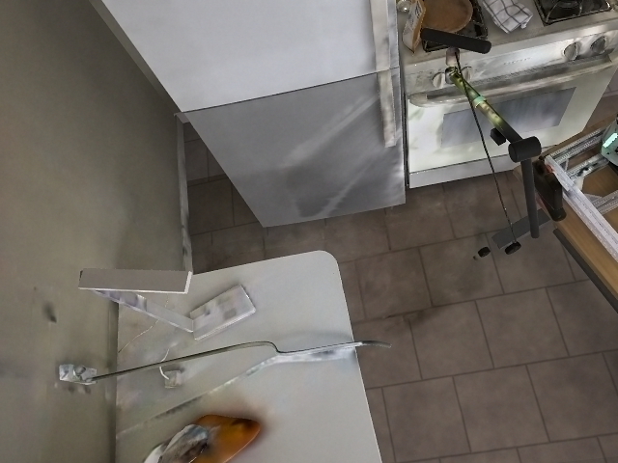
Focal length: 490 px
- Checking: how far is the white checkered towel located at (510,9) from my camera right now? Reply in plain English.
- I'd estimate 1.59 meters.
- Please compute the straight-line distance between the broiler drawer located at (484,167) and the fridge door located at (299,159). Reply in plain English.
- Around 0.93 meters, point to point.
- Looking at this photo, what's the depth of the desk lamp located at (221,308)? Reply in plain English.
- 1.60 meters from the camera.
- Tell me which of the dried mango bag located at (414,31) and the broiler drawer located at (484,167) sits nearer to the lens. Reply in plain English.
- That would be the dried mango bag.
